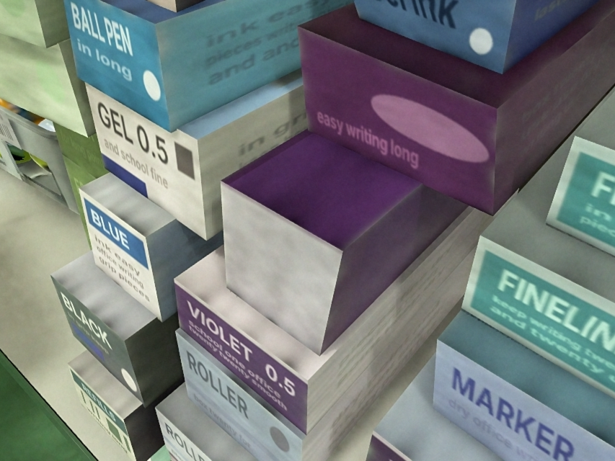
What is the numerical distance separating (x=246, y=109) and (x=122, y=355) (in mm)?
100

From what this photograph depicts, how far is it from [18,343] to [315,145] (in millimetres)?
254

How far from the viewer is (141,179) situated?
166 millimetres

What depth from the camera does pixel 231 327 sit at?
6.06 inches

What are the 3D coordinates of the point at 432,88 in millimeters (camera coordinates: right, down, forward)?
(28, -32, 121)

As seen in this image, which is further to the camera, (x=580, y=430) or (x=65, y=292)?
(x=65, y=292)

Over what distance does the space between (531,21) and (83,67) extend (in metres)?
0.120

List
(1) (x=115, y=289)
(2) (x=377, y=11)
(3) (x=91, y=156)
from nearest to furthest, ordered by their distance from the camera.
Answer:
1. (2) (x=377, y=11)
2. (1) (x=115, y=289)
3. (3) (x=91, y=156)

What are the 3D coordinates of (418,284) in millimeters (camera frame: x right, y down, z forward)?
(38, 19, 182)

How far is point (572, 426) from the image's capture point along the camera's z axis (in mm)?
117

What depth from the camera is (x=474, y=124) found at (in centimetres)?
11.9

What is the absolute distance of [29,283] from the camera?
34.3cm

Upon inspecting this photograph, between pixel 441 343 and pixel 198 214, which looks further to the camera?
pixel 198 214

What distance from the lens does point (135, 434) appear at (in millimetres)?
210

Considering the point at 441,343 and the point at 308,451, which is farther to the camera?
the point at 308,451

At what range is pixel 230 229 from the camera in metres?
0.142

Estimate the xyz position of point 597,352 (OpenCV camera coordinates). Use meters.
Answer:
(0.063, 0.027, 0.118)

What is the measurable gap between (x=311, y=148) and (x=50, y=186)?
335 millimetres

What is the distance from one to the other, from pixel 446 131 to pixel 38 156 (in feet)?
1.074

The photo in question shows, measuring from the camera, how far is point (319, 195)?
13.1 cm

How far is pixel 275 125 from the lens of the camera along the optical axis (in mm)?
159

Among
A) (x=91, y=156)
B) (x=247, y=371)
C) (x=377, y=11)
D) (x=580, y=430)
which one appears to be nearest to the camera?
(x=580, y=430)

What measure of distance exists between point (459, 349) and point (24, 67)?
0.160 m
